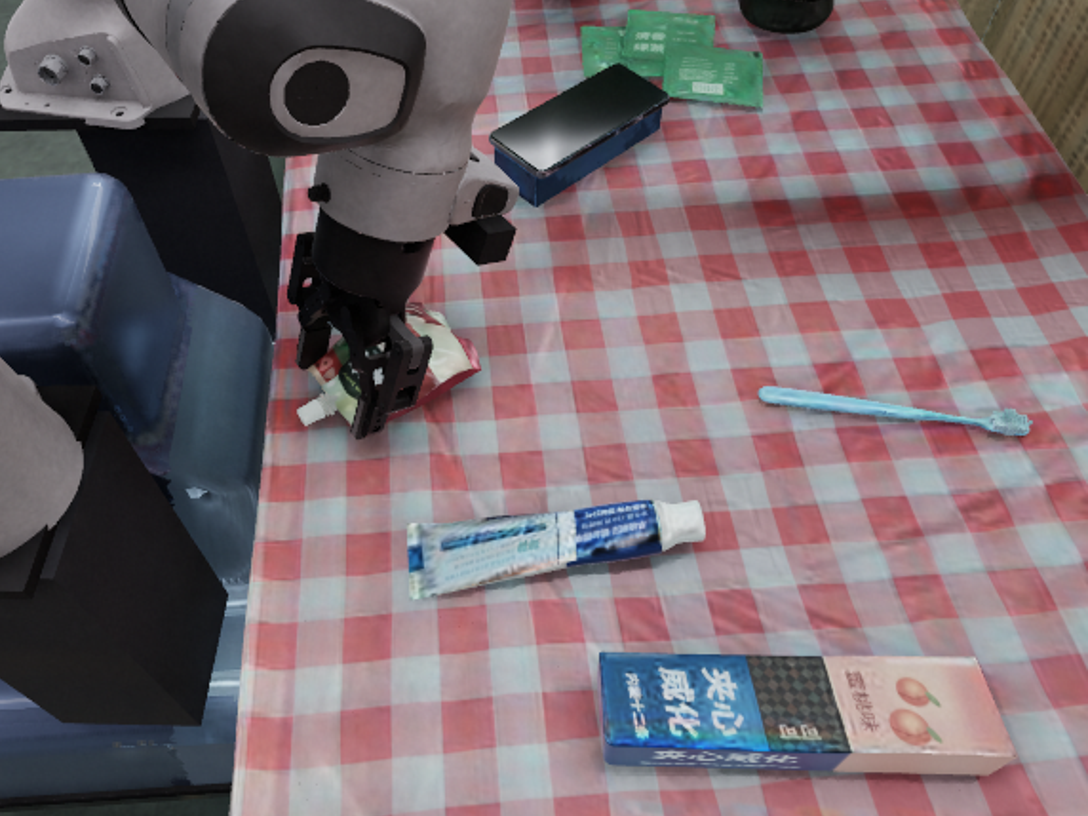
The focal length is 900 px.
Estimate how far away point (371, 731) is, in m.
0.539
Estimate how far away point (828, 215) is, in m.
0.778
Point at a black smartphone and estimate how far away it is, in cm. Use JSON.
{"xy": [567, 116], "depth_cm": 79.8}
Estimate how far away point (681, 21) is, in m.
0.946
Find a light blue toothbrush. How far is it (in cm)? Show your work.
Pixel: (1012, 425)
Endpoints: (761, 398), (1030, 424)
Size in pixels = √((1030 - 761)² + (424 - 398)²) = 270 px
Actual size ≈ 18.4 cm
Depth = focal length · actual size / size in pixels = 900 · 18.4 / 270 = 61.3 cm
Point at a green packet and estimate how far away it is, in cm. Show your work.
Pixel: (670, 25)
Endpoints: (626, 33), (712, 39)
Size in pixels = √((712 - 626)² + (39 - 33)²) = 86 px
Actual size ≈ 9.0 cm
Depth = focal length · actual size / size in pixels = 900 · 9.0 / 86 = 94.2 cm
